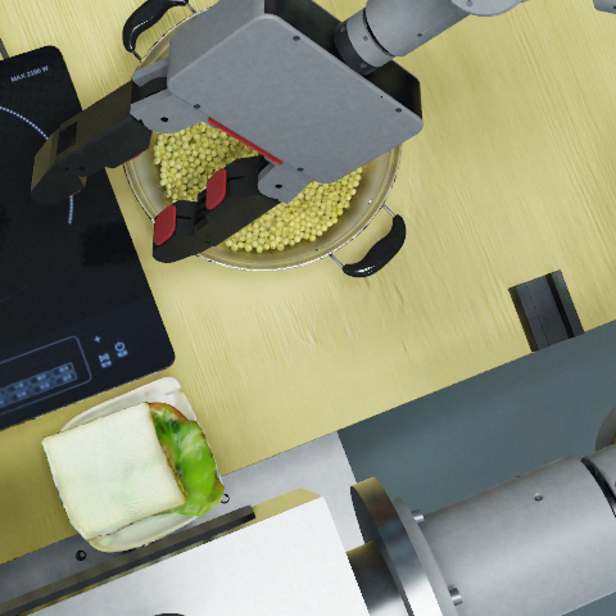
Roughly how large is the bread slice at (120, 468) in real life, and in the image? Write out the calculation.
Physical size ≈ 10.8 cm
Edges: (57, 492), (164, 452)
Size in the image = √((164 - 57)² + (492 - 452)²) = 114 px
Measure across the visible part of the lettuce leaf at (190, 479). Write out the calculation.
Physical size ≈ 9.3 cm
Edges: (184, 419), (194, 514)
Size in the image = √((194 - 184)² + (514 - 419)²) = 96 px
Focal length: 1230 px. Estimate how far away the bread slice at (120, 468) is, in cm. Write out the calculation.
Distance = focal length × physical size / size in the image = 1230 × 10.8 / 114 = 116.5 cm
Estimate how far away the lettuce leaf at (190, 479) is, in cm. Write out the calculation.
Distance = focal length × physical size / size in the image = 1230 × 9.3 / 96 = 119.2 cm
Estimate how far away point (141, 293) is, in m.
1.201
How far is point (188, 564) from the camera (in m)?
0.691
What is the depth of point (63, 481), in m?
1.187
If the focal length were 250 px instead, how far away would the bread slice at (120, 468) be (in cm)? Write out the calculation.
Distance = focal length × physical size / size in the image = 250 × 10.8 / 114 = 23.7 cm
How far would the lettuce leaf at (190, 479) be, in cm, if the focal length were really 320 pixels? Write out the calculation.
Distance = focal length × physical size / size in the image = 320 × 9.3 / 96 = 31.0 cm
